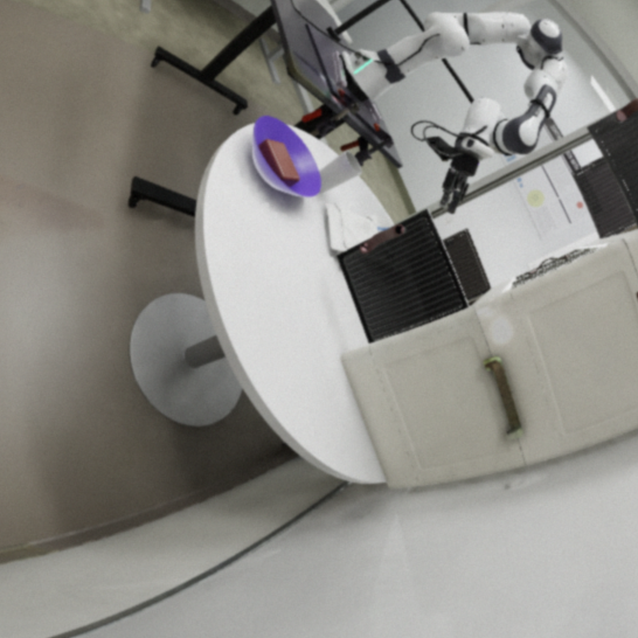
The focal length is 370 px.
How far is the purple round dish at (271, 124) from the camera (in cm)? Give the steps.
True span ≈ 18.9 cm
Edge pixels: (253, 129), (317, 193)
Span in the image = √((317 − 253)² + (193 − 129)²) = 91 px
Depth = focal length × true span / span in the image = 370 × 18.9 / 91 = 76.8 cm
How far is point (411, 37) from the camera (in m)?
0.976
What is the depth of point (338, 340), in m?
0.696
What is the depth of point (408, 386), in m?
0.605
